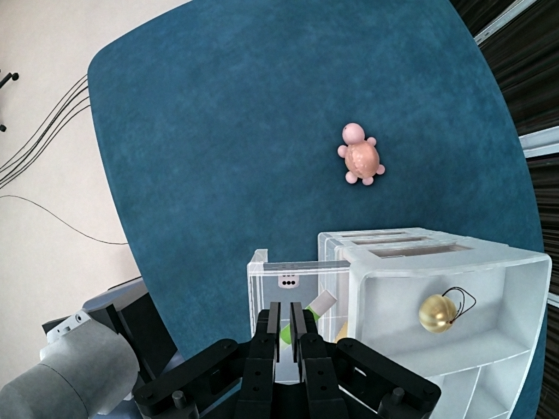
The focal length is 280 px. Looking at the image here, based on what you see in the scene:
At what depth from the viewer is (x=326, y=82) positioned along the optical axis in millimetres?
372

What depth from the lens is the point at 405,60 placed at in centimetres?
37.0

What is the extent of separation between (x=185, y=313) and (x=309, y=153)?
0.981 ft

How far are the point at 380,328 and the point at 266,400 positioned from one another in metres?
0.13

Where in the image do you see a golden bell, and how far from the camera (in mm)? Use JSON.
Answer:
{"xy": [439, 315], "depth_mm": 160}

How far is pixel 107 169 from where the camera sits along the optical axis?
378mm

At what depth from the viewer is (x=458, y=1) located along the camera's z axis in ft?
1.84

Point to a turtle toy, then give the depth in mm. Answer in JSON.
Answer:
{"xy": [368, 160], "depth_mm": 343}

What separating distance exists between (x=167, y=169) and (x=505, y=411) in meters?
0.50

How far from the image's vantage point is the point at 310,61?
0.37 m

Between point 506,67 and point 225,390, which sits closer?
point 225,390

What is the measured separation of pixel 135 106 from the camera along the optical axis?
37.6cm

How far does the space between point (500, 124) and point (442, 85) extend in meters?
0.14

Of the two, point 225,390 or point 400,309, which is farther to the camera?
point 400,309

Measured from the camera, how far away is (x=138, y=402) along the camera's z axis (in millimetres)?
79

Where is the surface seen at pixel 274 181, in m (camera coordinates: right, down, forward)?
(-0.007, -0.038, 0.376)

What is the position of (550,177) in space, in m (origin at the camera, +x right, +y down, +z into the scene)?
(0.561, -0.067, 0.370)

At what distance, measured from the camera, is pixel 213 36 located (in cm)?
37.2

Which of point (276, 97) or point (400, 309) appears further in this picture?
point (276, 97)
